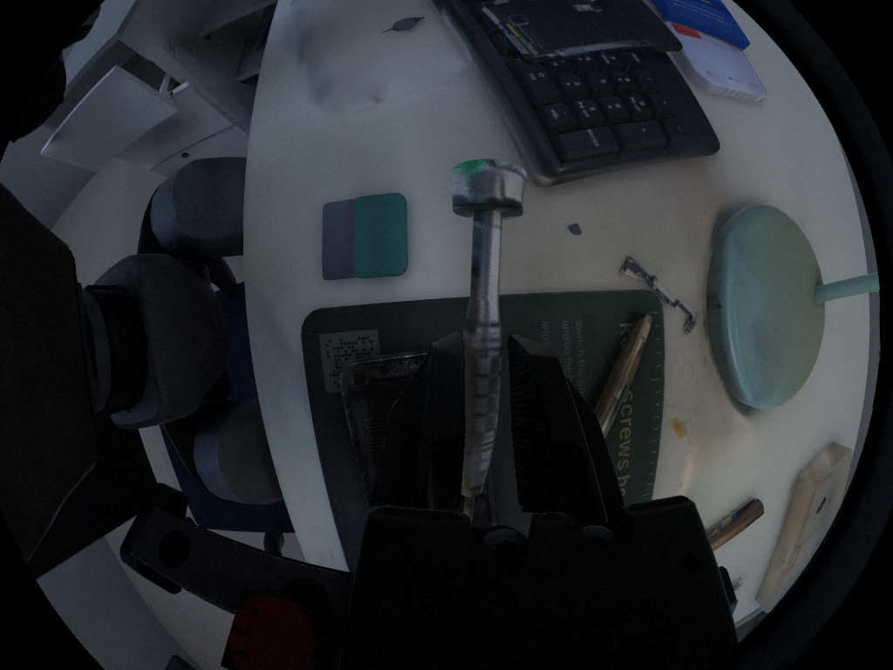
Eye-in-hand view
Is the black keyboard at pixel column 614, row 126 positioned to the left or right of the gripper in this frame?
Right

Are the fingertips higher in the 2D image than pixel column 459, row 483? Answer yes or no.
Yes

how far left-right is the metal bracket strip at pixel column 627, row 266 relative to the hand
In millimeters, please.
Right: 84 mm

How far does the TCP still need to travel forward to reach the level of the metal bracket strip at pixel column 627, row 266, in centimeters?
About 6.9 cm

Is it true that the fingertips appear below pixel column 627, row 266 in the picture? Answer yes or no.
Yes

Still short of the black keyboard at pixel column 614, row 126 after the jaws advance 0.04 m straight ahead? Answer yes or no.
Yes

